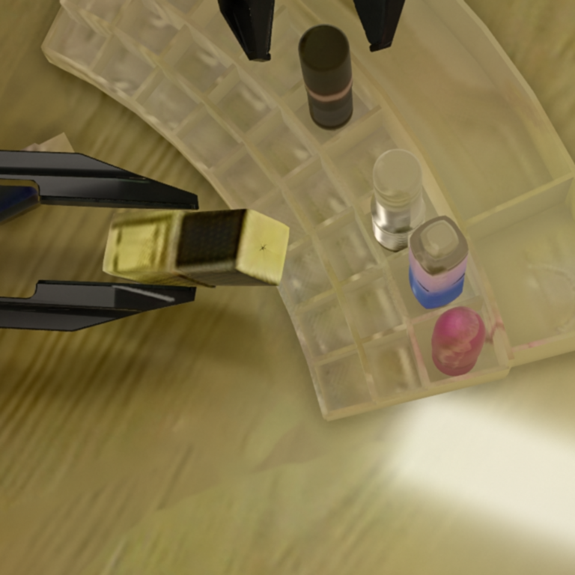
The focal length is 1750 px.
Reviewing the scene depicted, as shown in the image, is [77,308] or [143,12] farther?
[143,12]

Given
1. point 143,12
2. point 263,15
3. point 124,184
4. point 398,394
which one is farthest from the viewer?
point 143,12

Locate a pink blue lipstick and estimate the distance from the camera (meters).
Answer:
[435,251], 0.605 meters

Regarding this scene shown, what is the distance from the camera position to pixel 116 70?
71.5 centimetres

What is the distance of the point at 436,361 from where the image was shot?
670mm

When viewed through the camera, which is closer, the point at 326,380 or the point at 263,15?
the point at 263,15

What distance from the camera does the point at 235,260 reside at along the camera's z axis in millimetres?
545

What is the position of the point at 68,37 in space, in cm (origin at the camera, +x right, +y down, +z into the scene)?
(-9.0, -10.3, 71.9)

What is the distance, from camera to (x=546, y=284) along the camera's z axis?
688mm

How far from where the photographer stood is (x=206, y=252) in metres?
0.556

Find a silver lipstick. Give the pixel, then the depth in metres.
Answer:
(399, 168), 0.607 metres

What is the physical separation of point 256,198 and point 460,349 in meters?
0.123

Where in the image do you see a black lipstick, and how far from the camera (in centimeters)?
(329, 109), 67.5 centimeters

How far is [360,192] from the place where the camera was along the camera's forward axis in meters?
0.700

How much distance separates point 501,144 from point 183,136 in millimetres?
128

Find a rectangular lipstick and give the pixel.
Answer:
[224, 248]

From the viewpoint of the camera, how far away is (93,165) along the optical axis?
0.571 metres

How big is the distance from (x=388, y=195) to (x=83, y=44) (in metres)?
0.176

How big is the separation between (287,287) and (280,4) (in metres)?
0.112

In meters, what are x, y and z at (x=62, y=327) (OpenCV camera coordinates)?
(-0.073, 0.013, 0.568)

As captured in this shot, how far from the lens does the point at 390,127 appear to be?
0.690 metres
